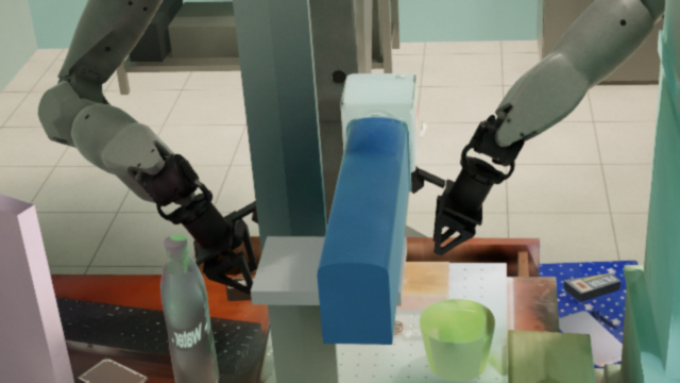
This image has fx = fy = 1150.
So how far away from us is the green plastic container located at <459, 357> in this picture in m?
~1.57 m
Depth estimate for the clear plastic bottle located at <186, 342>, please. Answer in m.
~1.60 m
Check which of the spot at pixel <503, 375> and the spot at pixel <80, 29> is farther from the camera.
the spot at pixel <80, 29>
How far is the spot at pixel <74, 45> from me, looking through this camera in m?
~2.07 m
Tell me how far it is between the clear plastic bottle located at <186, 342> and the green plastic container located at <459, 357>. Answer in m.
~0.38 m
Could you work out the distance between the spot at pixel <74, 45> and the spot at pixel <121, 146> in m?
~0.33 m
